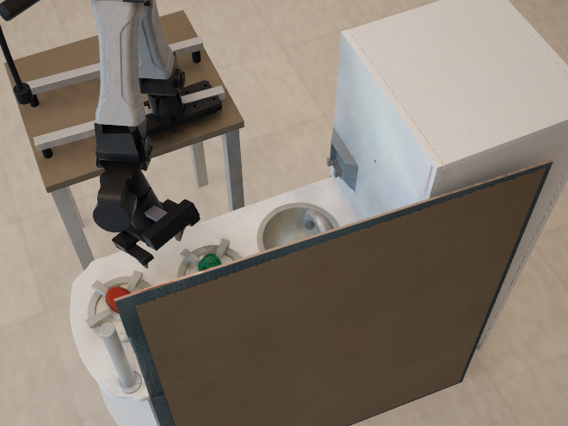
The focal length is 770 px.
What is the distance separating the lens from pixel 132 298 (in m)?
1.047

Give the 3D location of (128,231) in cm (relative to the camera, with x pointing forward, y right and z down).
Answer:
(127.5, -25.7, 3.1)

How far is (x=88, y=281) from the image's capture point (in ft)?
4.692

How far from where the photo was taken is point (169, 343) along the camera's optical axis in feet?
3.868

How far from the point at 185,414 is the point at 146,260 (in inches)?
13.24

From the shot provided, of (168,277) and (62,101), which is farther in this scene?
(62,101)

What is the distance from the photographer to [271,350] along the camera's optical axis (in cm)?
133.1

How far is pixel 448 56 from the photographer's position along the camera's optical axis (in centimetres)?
123.7

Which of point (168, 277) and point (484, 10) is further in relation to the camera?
point (168, 277)

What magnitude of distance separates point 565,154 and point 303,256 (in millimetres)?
468

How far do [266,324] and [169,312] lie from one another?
0.644ft

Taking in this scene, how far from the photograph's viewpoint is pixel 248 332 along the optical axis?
1248 millimetres

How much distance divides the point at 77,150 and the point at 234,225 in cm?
33.3

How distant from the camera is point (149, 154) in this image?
1.179 meters

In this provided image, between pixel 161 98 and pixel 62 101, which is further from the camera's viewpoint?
pixel 62 101

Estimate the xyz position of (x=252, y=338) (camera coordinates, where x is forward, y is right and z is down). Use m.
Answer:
(1.270, -0.052, 0.206)

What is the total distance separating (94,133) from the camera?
145.5 cm
